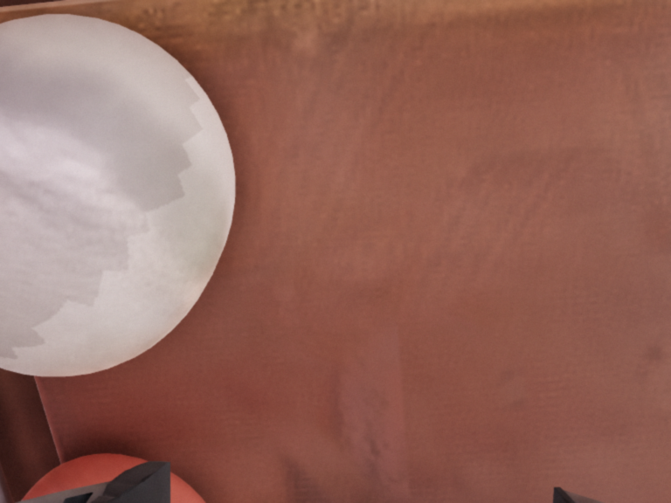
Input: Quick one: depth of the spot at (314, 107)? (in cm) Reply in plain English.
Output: Estimated at 17.8cm.
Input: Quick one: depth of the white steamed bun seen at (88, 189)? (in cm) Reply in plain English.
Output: Estimated at 13.2cm.
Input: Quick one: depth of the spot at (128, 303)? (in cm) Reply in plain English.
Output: Estimated at 14.3cm.
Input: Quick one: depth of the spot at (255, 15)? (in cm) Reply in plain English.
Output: Estimated at 17.0cm.
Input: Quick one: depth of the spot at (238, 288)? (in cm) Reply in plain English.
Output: Estimated at 19.9cm.
